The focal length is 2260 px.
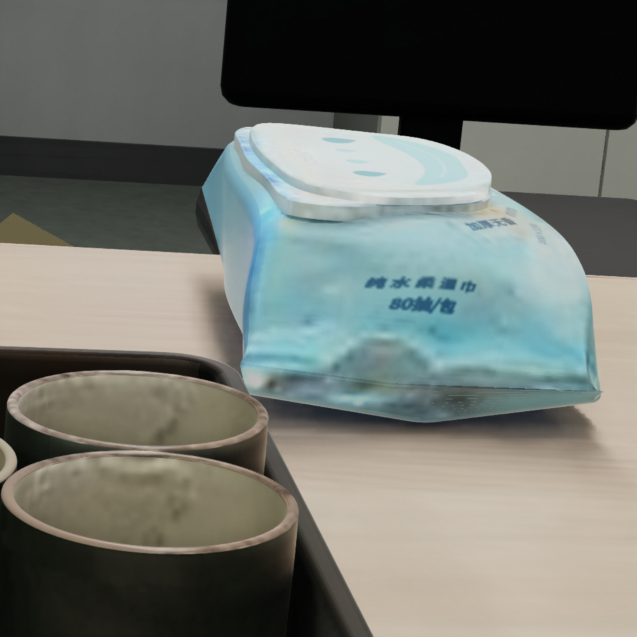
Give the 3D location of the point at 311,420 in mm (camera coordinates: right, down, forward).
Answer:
(-2, 29, 650)

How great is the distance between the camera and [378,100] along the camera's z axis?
6.964 feet

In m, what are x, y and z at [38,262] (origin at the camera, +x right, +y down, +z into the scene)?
(-0.099, -0.020, 0.801)

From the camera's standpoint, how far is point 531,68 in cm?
214.0

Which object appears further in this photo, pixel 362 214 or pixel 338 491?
pixel 362 214

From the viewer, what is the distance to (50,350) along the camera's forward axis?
1.858ft

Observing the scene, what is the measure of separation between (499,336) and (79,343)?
140 mm

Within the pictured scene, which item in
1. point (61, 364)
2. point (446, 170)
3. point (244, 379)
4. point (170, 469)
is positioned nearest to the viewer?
point (170, 469)

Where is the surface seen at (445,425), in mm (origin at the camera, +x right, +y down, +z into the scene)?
(37, 31, 657)

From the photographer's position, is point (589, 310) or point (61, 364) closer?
point (61, 364)

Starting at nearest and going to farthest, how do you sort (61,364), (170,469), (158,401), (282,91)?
(170,469) → (158,401) → (61,364) → (282,91)

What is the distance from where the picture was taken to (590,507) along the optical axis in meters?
0.598

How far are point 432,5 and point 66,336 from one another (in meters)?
1.439

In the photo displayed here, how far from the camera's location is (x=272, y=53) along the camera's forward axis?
6.866 feet

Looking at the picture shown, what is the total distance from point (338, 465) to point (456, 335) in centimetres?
5.8

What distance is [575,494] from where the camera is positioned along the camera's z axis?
608 millimetres

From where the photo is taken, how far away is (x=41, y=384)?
1.625 ft

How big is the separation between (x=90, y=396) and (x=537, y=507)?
143mm

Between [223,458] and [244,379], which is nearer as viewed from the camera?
[223,458]

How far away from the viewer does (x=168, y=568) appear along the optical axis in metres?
0.403

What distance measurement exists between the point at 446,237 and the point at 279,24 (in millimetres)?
1459

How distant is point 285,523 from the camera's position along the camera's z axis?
421mm

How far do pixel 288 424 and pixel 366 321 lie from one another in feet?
0.122
